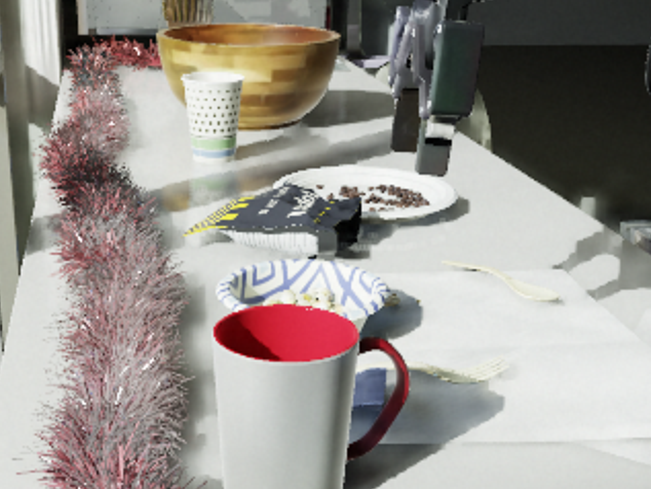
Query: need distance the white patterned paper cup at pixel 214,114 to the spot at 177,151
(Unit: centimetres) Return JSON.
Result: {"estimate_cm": 12.6}
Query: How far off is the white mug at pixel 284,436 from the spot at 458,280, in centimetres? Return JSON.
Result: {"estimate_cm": 45.6}
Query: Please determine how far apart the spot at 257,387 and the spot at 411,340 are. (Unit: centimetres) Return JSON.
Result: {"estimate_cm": 31.1}
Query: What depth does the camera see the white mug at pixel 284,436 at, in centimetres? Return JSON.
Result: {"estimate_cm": 55.9}
